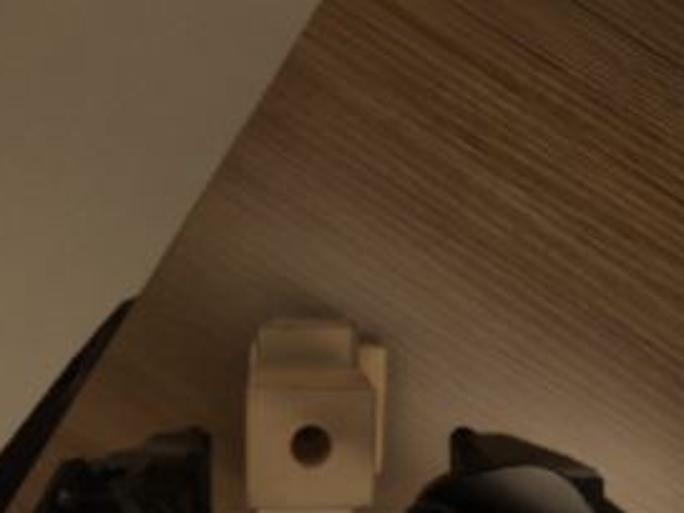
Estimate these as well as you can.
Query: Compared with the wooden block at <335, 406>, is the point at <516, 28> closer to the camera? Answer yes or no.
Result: no
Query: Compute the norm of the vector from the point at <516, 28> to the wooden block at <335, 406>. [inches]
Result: Somewhere around 6.5 in.
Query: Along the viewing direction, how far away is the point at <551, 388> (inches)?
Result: About 12.6 in from the camera.
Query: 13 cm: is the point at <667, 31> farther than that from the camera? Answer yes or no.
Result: yes
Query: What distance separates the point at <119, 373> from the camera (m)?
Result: Its depth is about 0.312 m.
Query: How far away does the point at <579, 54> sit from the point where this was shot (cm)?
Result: The camera is 32.0 cm from the point at <579, 54>.
